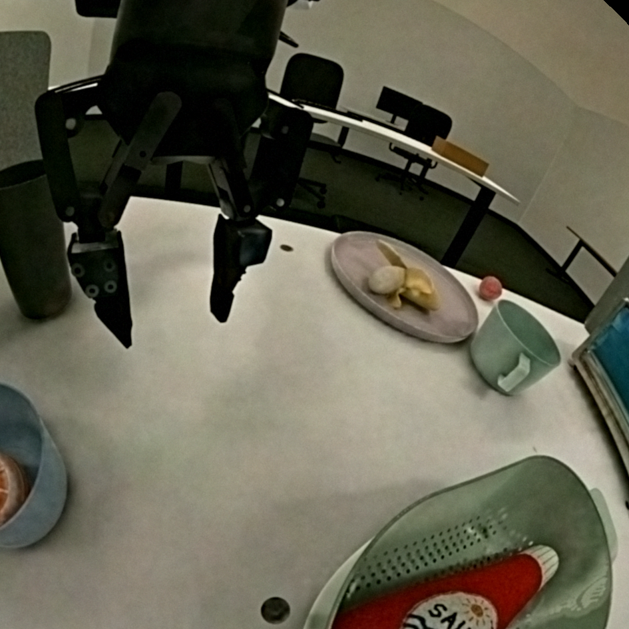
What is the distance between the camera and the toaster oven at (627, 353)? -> Approx. 39.5 centimetres
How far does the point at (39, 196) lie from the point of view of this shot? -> Approx. 18.1 centimetres
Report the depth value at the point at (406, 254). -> Approx. 60.3 centimetres
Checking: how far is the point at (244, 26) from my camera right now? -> Approx. 8.5 centimetres
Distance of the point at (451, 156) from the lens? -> Approx. 139.3 centimetres
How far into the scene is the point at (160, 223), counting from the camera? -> Approx. 44.2 centimetres
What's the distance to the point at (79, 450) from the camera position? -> Approx. 17.9 centimetres
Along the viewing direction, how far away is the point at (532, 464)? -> Approx. 18.8 centimetres
